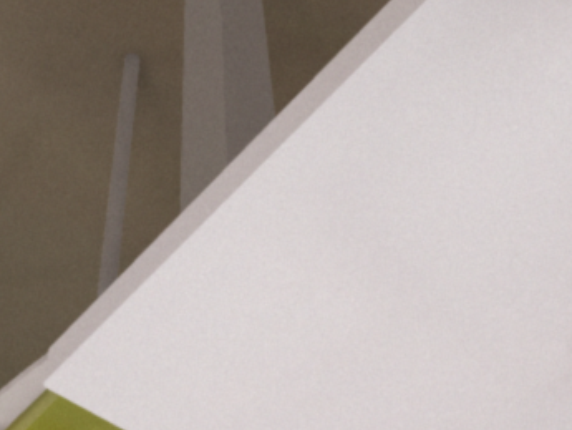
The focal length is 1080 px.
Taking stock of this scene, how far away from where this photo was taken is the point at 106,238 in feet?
3.420

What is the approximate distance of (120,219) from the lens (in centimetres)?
106.1

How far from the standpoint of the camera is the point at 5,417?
0.921m

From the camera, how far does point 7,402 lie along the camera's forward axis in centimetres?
91.0

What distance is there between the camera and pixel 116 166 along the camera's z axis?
110.6cm

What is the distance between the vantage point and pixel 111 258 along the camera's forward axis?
1.025 m

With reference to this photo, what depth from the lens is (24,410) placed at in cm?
91.9

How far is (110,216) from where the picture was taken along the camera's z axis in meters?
1.061
